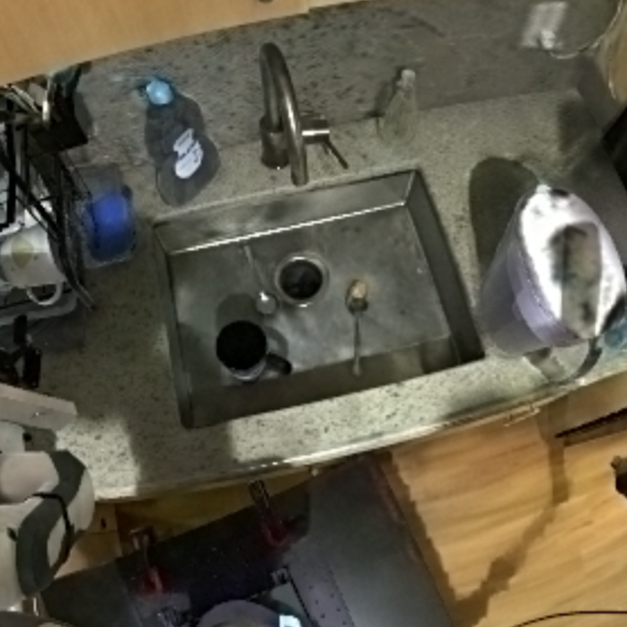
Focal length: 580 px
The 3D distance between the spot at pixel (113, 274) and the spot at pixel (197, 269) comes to 21.0cm.
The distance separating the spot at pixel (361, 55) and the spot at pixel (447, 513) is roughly 134.6cm.
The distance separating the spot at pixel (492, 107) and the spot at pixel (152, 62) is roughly 70.8cm.
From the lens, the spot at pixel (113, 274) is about 98.4cm away.
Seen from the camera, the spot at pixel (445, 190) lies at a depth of 105.7cm.
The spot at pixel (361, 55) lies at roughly 92.0cm from the camera.
